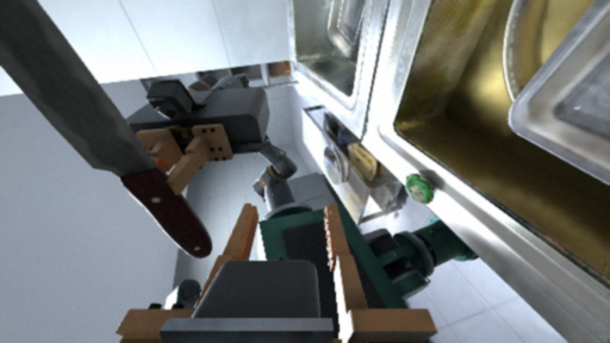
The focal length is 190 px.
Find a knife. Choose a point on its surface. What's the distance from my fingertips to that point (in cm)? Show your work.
Where the fingertips would meet: at (290, 212), depth ~ 12.2 cm
Knife: at (36, 63), depth ~ 8.3 cm
Ahead = object depth - fingertip depth = 8.3 - 12.2 = -3.9 cm
Right of the fingertips ~ -11.0 cm
Down from the fingertips ~ -7.3 cm
Distance = sqrt(ahead**2 + right**2 + down**2) = sqrt((-3.9)**2 + (-11.0)**2 + (-7.3)**2) = 13.8 cm
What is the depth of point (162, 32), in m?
0.974
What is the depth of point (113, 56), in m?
0.968
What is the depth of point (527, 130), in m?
0.221
